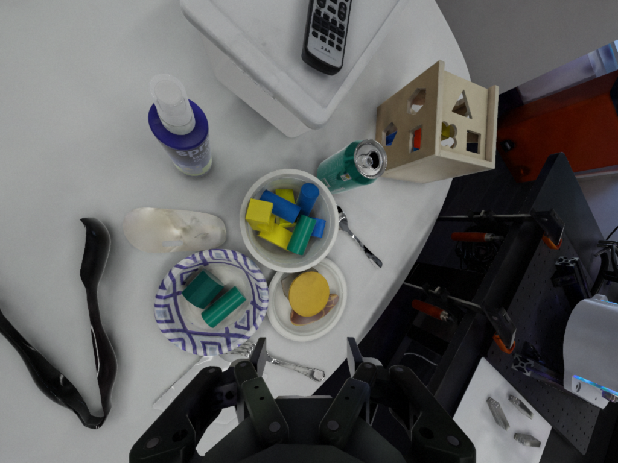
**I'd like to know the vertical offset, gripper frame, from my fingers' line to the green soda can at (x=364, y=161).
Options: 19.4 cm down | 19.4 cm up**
19.4 cm up

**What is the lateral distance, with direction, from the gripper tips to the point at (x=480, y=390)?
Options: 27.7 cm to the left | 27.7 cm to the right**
27.7 cm to the right

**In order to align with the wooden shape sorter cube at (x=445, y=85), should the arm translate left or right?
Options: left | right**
right

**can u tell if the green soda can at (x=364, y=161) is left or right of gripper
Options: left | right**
right

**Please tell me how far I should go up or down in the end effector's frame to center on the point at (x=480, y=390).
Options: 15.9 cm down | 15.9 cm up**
15.9 cm down

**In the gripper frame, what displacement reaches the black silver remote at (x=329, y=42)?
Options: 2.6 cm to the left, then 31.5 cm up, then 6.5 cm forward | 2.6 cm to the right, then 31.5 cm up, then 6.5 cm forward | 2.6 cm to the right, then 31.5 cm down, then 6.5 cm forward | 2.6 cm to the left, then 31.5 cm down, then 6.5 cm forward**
2.6 cm to the right, then 31.5 cm up, then 6.5 cm forward

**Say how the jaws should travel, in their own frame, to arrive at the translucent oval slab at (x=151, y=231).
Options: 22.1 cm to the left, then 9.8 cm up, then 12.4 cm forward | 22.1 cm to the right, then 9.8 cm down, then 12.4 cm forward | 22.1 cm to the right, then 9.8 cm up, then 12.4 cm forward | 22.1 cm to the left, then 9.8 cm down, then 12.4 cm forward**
22.1 cm to the left, then 9.8 cm up, then 12.4 cm forward

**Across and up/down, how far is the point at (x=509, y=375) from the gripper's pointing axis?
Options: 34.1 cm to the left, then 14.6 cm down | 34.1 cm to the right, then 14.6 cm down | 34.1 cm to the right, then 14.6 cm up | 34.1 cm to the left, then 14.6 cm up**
34.1 cm to the right, then 14.6 cm down

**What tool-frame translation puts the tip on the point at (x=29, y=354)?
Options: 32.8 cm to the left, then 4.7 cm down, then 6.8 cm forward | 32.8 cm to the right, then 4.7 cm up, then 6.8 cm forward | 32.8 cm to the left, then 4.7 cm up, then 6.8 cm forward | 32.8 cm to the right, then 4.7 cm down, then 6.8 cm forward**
32.8 cm to the left, then 4.7 cm down, then 6.8 cm forward

